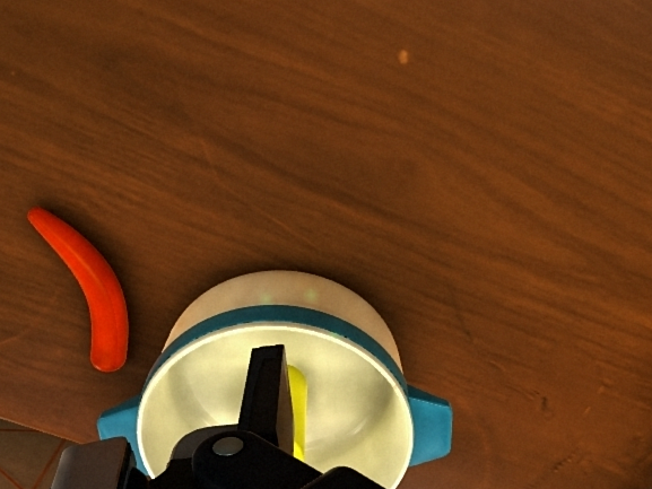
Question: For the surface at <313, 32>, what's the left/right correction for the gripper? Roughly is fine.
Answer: Left 0.04 meters

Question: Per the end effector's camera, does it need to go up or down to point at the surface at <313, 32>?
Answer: Up

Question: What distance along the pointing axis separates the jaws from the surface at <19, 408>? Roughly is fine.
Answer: Roughly 0.18 meters

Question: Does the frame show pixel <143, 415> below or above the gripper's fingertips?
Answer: Below

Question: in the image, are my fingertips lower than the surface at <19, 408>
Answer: No

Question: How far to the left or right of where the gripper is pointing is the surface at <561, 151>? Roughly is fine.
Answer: Right 0.07 meters

